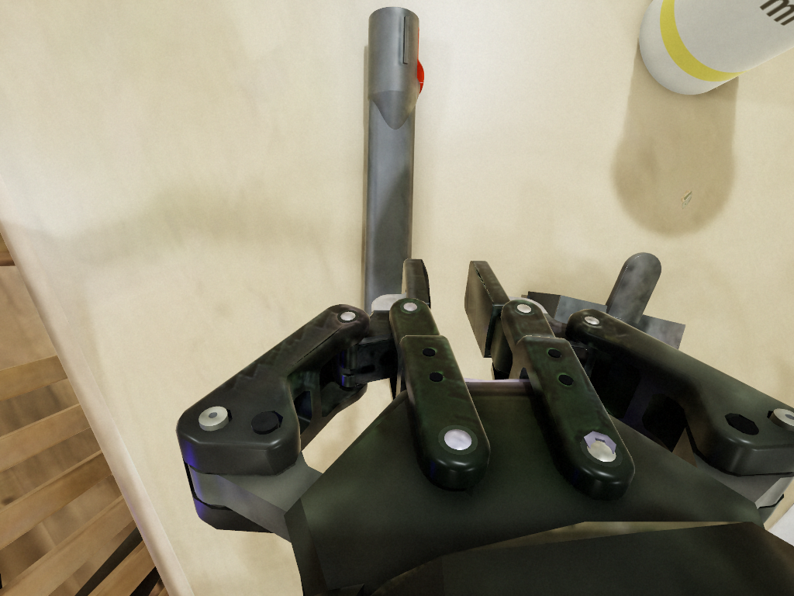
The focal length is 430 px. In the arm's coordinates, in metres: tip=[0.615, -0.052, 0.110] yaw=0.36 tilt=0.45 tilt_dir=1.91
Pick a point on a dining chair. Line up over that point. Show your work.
Dining chair: at (44, 582)
Spot straight below the gripper: (410, 276)
Error right in the image ≈ -0.243 m
Error up in the image ≈ -0.217 m
Image right, in the arm's axes = (cos(yaw), sin(yaw)) = (cos(0.36), sin(0.36)) = (0.936, 0.352)
Image up, in the arm's axes = (-sin(yaw), cos(yaw)) = (-0.352, 0.936)
Move = error right × image right + error up × image up = -0.243 × (0.936, 0.352) + (-0.217) × (-0.352, 0.936) = (-0.151, -0.289) m
Goal = tip + move = (0.615, -0.052) + (-0.151, -0.289) = (0.464, -0.341) m
Length of the move = √((-0.151)² + (-0.289)²) = 0.326 m
Lined up before moving (within 0.02 m)? 0.326 ≥ 0.02, so no
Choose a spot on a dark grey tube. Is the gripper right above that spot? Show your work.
Dark grey tube: at (388, 60)
Spot straight below the gripper: (410, 276)
Error right in the image ≈ -0.021 m
Error up in the image ≈ 0.138 m
Image right, in the arm's axes = (cos(yaw), sin(yaw)) = (cos(0.36), sin(0.36)) = (0.936, 0.352)
Image up, in the arm's axes = (-sin(yaw), cos(yaw)) = (-0.352, 0.936)
Move = error right × image right + error up × image up = -0.021 × (0.936, 0.352) + 0.138 × (-0.352, 0.936) = (-0.068, 0.122) m
Goal = tip + move = (0.615, -0.052) + (-0.068, 0.122) = (0.547, 0.070) m
Length of the move = √((-0.068)² + 0.122²) = 0.140 m
Lined up (within 0.02 m)? 0.140 ≥ 0.02, so no
